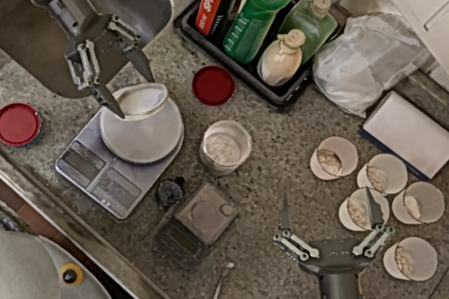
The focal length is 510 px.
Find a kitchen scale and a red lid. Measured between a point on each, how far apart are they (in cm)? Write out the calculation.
Kitchen scale: at (108, 170), depth ≈ 88.8 cm
Red lid: at (216, 79), depth ≈ 97.0 cm
Offset across the image ≈ 26.4 cm
Depth offset = 97.0 − 88.8 = 8.2 cm
Straight-line distance = √(offset across the image² + depth offset²) = √(26.4² + 8.2²) = 27.6 cm
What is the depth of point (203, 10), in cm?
92.3
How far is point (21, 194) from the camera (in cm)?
88.7
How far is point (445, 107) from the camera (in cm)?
92.4
